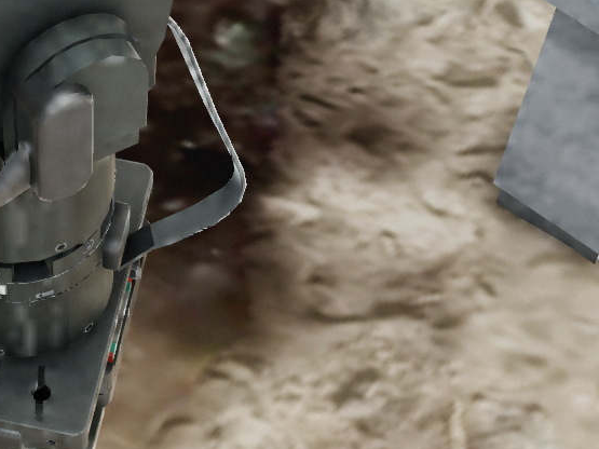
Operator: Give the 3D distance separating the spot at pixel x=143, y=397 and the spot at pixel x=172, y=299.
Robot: 4.4cm
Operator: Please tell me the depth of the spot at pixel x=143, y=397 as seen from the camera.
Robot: 74.1cm
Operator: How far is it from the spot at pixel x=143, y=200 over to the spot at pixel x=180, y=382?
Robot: 11.1cm
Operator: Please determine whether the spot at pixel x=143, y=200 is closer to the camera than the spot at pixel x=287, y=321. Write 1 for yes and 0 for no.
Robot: 1
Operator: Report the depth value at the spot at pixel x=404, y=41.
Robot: 84.7cm
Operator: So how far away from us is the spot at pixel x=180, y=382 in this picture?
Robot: 74.8cm
